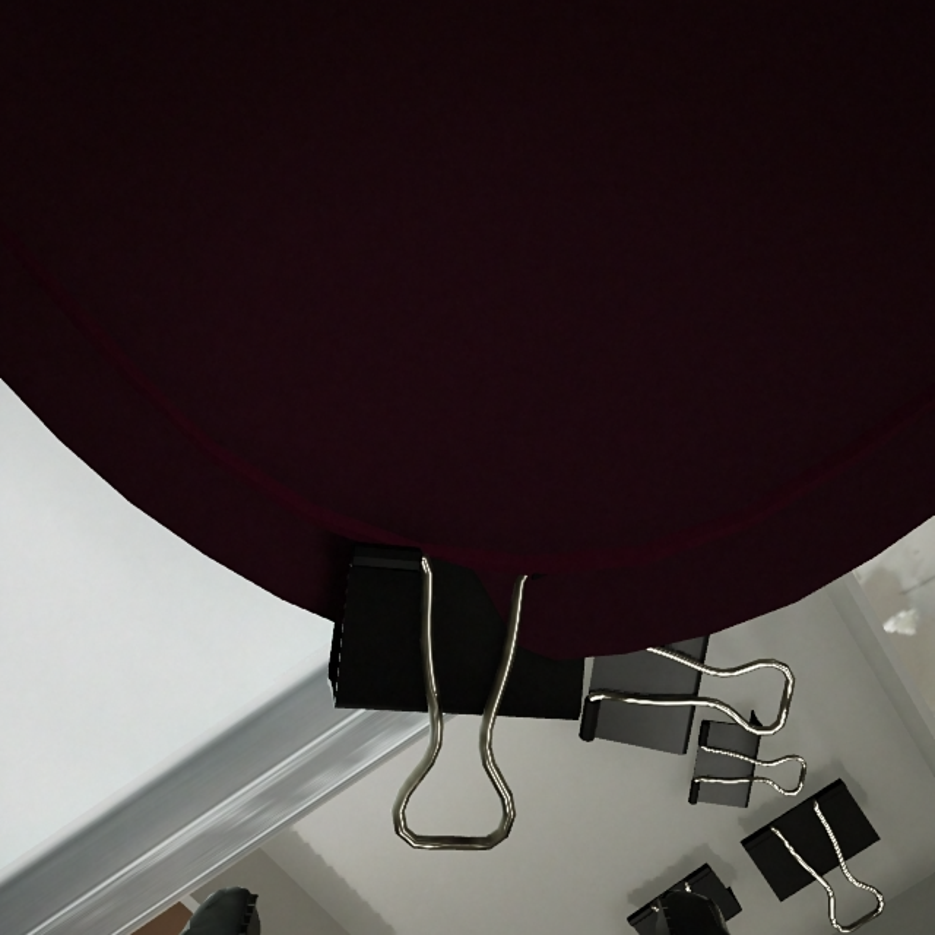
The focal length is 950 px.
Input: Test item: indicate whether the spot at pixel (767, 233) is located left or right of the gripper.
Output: Right
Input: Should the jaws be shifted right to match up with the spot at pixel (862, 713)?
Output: Yes
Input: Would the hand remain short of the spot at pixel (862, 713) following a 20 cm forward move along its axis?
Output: No
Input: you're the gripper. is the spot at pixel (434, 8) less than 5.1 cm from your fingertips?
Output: No
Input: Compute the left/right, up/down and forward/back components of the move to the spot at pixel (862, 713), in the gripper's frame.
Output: Right by 8.5 cm; down by 5.4 cm; forward by 9.2 cm
